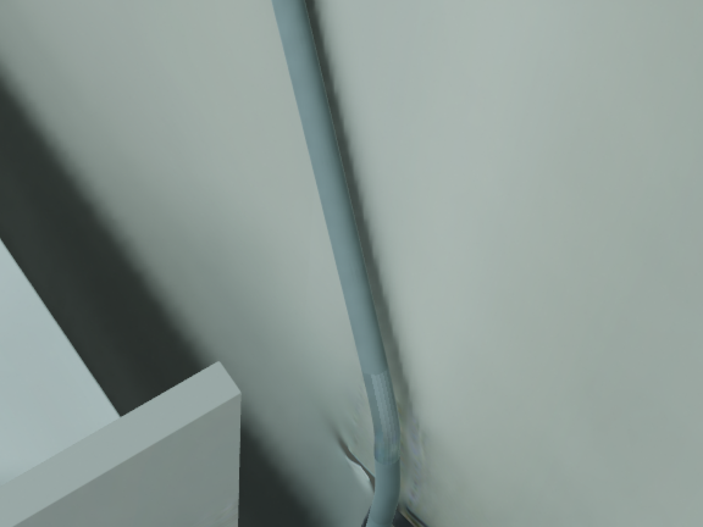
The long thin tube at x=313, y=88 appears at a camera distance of 39 centimeters.
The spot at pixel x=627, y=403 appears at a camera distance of 34 centimeters.
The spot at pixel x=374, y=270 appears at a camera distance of 44 centimeters.
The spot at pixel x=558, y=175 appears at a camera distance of 32 centimeters.
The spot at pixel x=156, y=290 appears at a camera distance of 68 centimeters.
